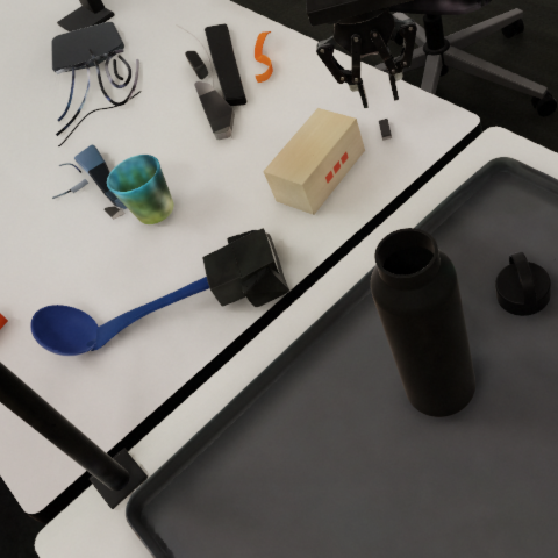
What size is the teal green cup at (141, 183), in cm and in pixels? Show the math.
Actual span ≈ 9.7 cm
Edge pixels: (120, 161), (170, 213)
Apparent span = √((170 − 120)² + (213 − 161)²) = 72 px
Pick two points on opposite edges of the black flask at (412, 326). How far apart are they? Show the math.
Actual span ≈ 7.1 cm
Edge pixels: (386, 335), (462, 310)
Apparent span = √((462 − 386)² + (335 − 310)²) = 80 px
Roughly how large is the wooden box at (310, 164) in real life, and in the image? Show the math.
Actual span ≈ 15.1 cm
Edge pixels: (280, 203), (350, 116)
Apparent span = √((350 − 280)² + (203 − 116)²) = 112 px
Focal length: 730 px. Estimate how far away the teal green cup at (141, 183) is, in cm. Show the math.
Distance = focal length × actual span / apparent span = 730 × 9.7 / 72 = 98.3 cm
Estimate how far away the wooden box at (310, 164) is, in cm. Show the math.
Distance = focal length × actual span / apparent span = 730 × 15.1 / 112 = 98.4 cm
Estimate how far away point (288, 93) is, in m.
1.15
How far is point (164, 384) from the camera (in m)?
0.86
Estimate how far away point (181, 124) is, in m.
1.16
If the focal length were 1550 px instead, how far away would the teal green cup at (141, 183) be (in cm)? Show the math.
Distance = focal length × actual span / apparent span = 1550 × 9.7 / 72 = 208.8 cm
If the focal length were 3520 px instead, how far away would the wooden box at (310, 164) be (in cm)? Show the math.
Distance = focal length × actual span / apparent span = 3520 × 15.1 / 112 = 474.6 cm
